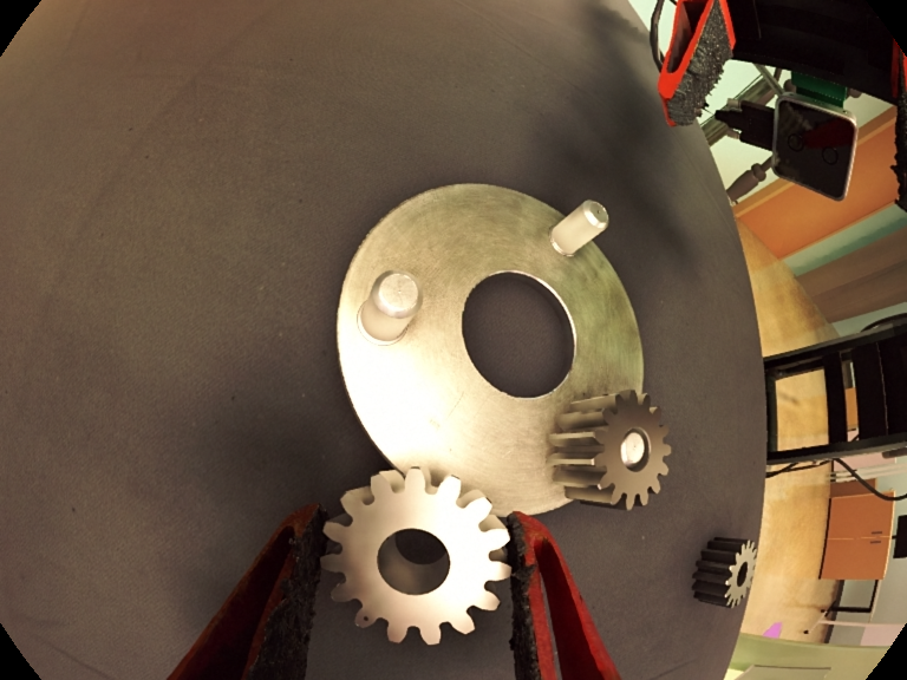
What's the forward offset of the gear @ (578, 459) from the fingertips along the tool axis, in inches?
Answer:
1.1 inches or so.
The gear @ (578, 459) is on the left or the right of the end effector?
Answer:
Confirmed: right.
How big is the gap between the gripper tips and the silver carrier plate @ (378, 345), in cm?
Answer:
5.8 centimetres, roughly.
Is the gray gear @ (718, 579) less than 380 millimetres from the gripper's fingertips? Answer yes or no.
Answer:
Yes.
